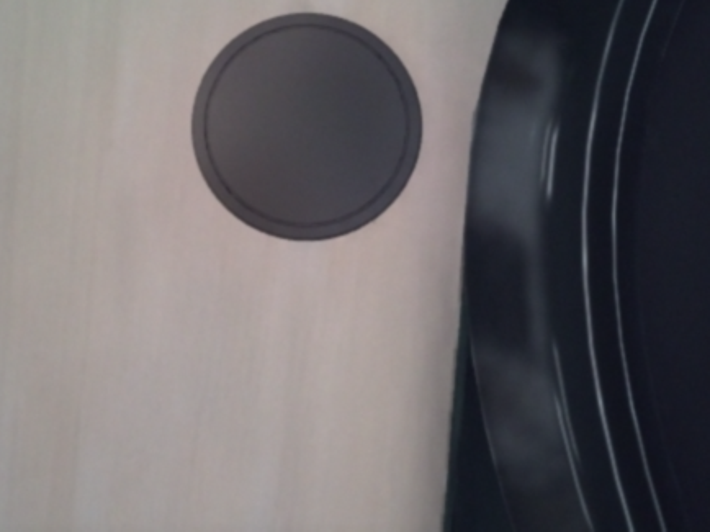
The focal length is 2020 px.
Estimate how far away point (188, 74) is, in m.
0.44
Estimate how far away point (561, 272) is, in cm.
20.2
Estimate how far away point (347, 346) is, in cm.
43.1
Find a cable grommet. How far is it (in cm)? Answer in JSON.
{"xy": [339, 107], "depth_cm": 43.5}
